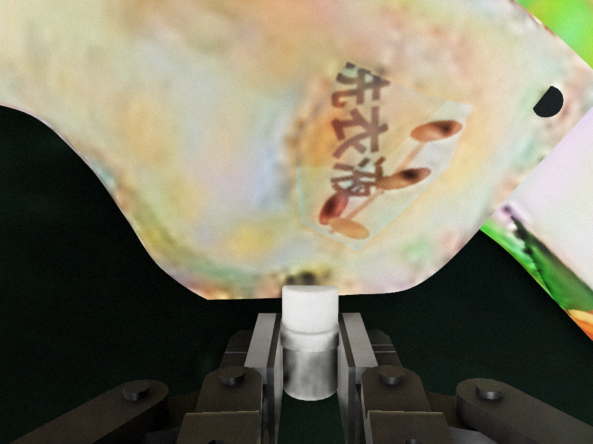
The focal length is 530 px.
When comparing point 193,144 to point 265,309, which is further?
point 265,309

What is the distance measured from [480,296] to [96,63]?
0.160m

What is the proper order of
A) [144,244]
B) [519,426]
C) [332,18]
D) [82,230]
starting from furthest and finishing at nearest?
[82,230] > [144,244] > [332,18] > [519,426]

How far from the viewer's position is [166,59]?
12.4 centimetres

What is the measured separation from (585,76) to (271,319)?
0.102 metres

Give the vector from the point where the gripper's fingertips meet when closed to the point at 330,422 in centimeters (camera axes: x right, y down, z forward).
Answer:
(1.0, 4.6, 7.3)

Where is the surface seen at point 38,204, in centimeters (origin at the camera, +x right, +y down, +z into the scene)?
(-10.1, -0.7, 20.7)

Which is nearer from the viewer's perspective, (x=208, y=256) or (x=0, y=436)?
(x=208, y=256)

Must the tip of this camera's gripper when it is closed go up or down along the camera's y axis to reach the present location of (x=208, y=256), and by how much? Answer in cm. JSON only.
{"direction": "up", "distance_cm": 2.8}

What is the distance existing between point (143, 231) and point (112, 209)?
0.240 ft

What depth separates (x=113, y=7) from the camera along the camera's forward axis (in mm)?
122

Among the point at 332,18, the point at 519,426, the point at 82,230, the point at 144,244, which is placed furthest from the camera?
the point at 82,230

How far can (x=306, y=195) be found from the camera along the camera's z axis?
127 millimetres

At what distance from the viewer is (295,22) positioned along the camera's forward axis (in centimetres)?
12.0

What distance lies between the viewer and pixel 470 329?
211mm

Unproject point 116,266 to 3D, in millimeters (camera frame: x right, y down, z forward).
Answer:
(-71, 18, 210)

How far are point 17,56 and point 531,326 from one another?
198 millimetres

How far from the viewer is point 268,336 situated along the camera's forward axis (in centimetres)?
13.3

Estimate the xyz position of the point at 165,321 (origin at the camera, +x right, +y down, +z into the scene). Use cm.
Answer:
(-5.3, 4.0, 21.4)

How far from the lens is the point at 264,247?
0.448 ft

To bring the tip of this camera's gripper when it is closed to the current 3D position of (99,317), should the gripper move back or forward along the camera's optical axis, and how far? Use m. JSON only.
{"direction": "forward", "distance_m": 0.067}

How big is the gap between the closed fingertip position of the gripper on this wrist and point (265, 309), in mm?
67

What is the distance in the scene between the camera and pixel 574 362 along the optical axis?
21.3 centimetres

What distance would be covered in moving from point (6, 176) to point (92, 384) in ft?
0.298

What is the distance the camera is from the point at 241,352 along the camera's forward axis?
0.133 meters

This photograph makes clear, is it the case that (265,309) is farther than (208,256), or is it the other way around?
(265,309)

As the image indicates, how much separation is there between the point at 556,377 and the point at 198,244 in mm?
161
